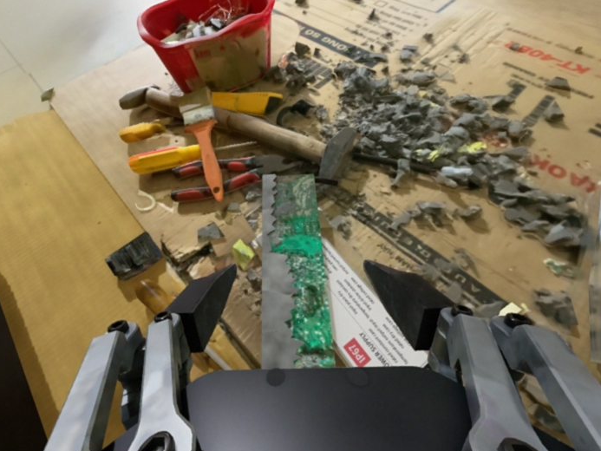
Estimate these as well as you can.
[request] Which of the two, the spot at x=291, y=59 or the green circuit board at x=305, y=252, is closer to the fingers of the gripper?
A: the spot at x=291, y=59
B: the green circuit board
[reply] B: the green circuit board
[request] The gripper must shift which way to line up with the spot at x=337, y=330, left or right?
A: right
B: left
[reply] A: right
[request] How far up or down in the gripper frame must the TCP shift to be aligned with the spot at x=337, y=330?
A: up 8cm
B: down 8cm
[reply] B: down 8cm
